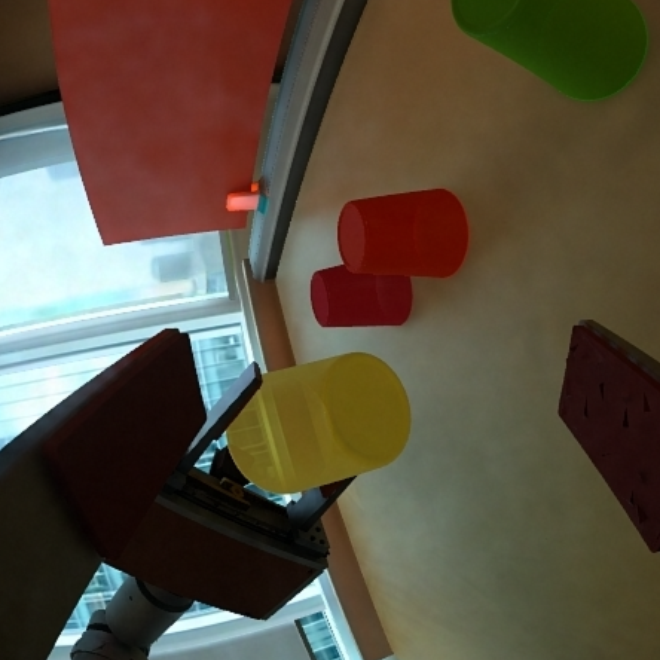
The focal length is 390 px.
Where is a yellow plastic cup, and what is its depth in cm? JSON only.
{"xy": [357, 428], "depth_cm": 16.4}
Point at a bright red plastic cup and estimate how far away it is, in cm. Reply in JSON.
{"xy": [421, 226], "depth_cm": 27.0}
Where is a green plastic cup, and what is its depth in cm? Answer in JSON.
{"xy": [576, 28], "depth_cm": 11.6}
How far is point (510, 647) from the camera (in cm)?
29.7
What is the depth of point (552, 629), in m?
0.24
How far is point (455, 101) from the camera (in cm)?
26.5
